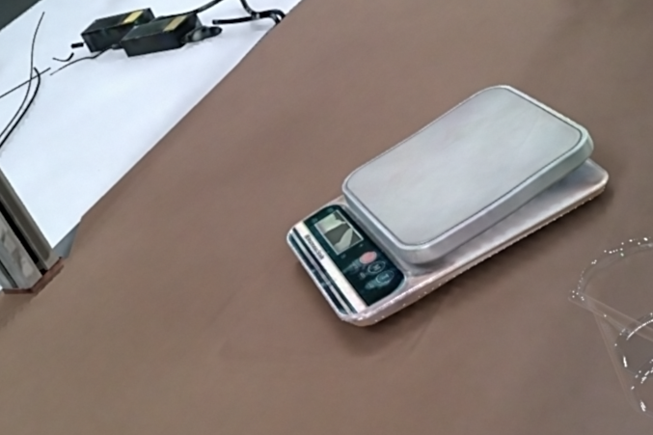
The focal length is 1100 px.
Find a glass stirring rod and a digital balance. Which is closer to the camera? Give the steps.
Glass stirring rod: pixel (611, 314), depth: about 46.9 cm
Digital balance: pixel (461, 198), depth: about 69.9 cm
Comparison: 46.9 < 69.9
Closer to the camera: glass stirring rod
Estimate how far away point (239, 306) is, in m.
0.778
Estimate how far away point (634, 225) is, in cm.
66.6
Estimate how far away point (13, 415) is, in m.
0.782
